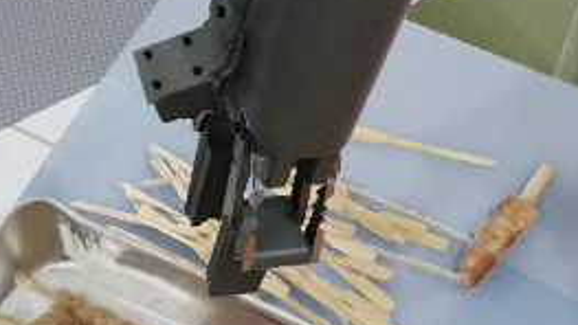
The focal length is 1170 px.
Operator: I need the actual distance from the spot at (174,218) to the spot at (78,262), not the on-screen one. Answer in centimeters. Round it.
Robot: roughly 7 cm
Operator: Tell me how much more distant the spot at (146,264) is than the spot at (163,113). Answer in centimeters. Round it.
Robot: roughly 24 cm
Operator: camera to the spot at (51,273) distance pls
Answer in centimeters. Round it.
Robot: roughly 73 cm
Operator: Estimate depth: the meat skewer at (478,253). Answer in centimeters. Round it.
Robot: roughly 73 cm
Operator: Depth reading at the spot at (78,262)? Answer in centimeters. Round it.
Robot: roughly 72 cm
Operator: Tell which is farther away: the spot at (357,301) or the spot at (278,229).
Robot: the spot at (357,301)
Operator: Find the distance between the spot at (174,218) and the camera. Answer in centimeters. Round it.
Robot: roughly 74 cm
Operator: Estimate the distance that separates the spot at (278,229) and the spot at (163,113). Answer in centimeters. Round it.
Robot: roughly 7 cm
